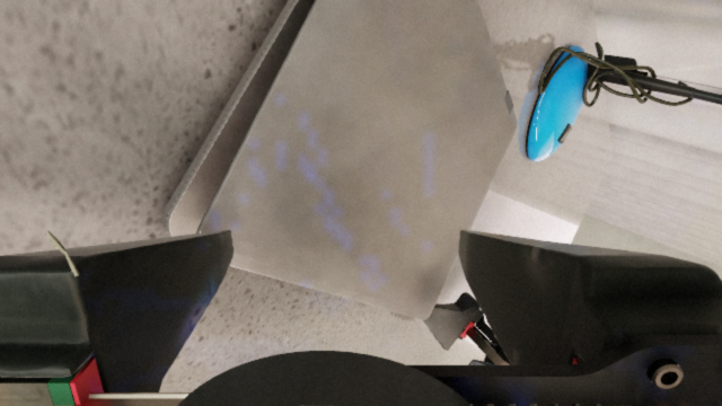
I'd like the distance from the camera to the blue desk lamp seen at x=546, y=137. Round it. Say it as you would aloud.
fifty-four centimetres
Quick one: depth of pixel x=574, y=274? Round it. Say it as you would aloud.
ten centimetres
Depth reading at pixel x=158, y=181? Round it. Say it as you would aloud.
nineteen centimetres
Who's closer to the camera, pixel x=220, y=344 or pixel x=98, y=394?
pixel x=98, y=394
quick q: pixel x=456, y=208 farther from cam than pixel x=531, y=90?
no
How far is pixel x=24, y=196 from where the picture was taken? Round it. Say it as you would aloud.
fifteen centimetres
